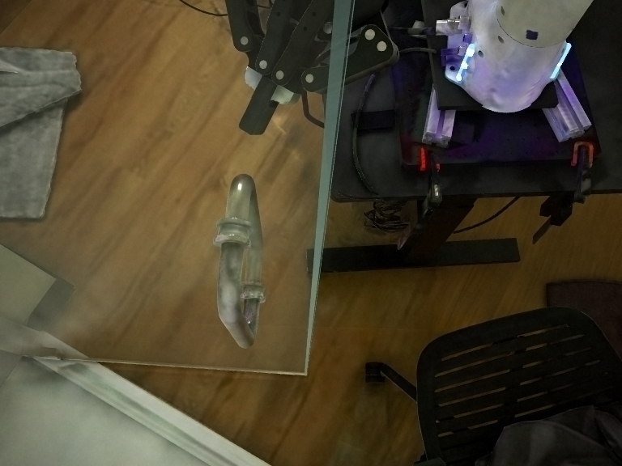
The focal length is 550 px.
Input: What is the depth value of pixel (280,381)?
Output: 1.52 m
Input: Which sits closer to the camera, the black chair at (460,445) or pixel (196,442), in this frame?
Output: The black chair at (460,445)
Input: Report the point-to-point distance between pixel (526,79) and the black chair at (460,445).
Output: 0.68 m
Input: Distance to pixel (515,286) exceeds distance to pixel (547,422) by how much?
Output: 0.58 m
